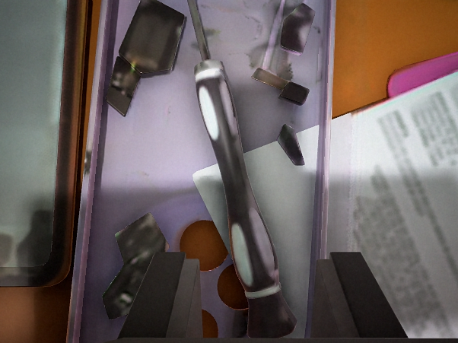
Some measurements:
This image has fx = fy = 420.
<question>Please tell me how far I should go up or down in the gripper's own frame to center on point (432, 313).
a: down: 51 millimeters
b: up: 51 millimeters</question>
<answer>a: down: 51 millimeters</answer>
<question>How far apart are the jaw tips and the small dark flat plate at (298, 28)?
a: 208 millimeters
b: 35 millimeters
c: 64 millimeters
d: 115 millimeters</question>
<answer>d: 115 millimeters</answer>
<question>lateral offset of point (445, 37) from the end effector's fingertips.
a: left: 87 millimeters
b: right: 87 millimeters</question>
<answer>b: right: 87 millimeters</answer>
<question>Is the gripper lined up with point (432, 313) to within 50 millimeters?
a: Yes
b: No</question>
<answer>b: No</answer>
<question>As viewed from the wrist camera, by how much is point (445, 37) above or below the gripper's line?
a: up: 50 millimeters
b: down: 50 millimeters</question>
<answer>a: up: 50 millimeters</answer>
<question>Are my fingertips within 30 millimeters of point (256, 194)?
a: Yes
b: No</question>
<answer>b: No</answer>
